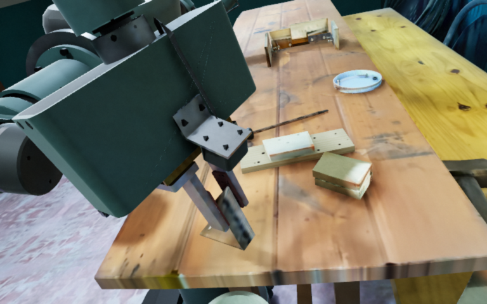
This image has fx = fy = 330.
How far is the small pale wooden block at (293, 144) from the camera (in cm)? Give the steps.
Actual size ≈ 7.5 cm
Edges: (265, 150), (312, 141)
Size in the image = √((312 - 265)² + (150 - 141)²) = 48 px
Distance = focal length · actual size / size in the image = 330 · 7.5 / 48 = 51.6 cm
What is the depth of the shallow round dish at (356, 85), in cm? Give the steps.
Actual size ≈ 9.8 cm
Edges: (333, 81), (381, 81)
Size in the image = 381 - 333 = 48 px
Distance = focal length · actual size / size in the image = 330 · 9.8 / 48 = 67.4 cm
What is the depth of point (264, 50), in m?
1.055
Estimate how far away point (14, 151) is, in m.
0.310
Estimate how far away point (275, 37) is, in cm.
101.4
